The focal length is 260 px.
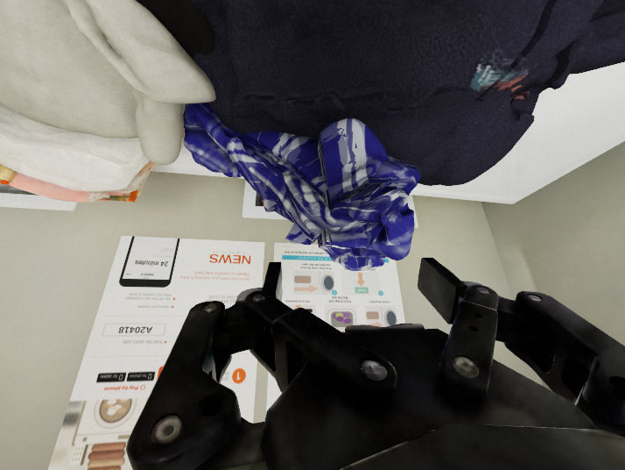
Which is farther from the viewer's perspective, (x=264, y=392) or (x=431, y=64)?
(x=264, y=392)

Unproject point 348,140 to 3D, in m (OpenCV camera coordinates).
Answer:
(0.041, -0.106, 0.289)

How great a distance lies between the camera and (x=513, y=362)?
78.7 centimetres

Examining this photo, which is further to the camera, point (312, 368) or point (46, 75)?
point (46, 75)

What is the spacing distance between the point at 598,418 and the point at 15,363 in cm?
95.6

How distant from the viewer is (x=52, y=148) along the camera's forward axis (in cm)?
40.7

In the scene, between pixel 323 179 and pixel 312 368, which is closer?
pixel 312 368

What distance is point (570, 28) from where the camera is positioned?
0.908 ft

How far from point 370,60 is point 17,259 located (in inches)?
38.15

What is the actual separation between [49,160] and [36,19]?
0.222 m

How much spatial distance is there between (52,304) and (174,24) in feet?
2.457

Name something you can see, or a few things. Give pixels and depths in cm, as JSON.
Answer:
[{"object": "blue checkered shirt", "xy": [352, 222], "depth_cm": 30.3}]

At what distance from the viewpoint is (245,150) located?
0.329 m

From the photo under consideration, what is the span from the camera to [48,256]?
687 millimetres

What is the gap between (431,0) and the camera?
0.779 feet

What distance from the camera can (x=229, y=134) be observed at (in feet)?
1.151

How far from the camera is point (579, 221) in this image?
0.731m

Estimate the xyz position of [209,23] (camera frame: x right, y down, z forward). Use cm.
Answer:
(-11.2, -23.0, 27.7)
